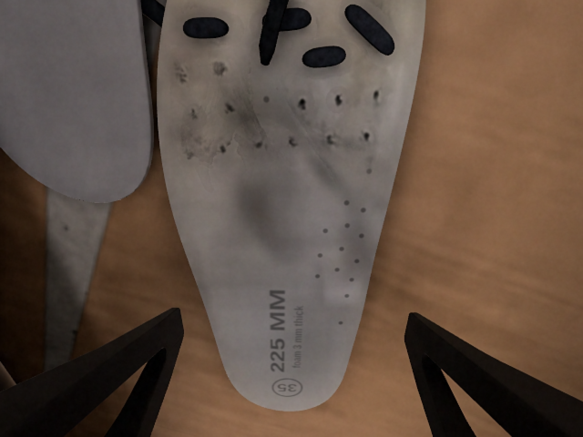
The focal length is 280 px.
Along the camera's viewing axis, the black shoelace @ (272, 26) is 8cm out.
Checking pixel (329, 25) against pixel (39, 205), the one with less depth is pixel (329, 25).
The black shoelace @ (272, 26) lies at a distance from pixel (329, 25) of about 2cm.
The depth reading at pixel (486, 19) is 9cm.
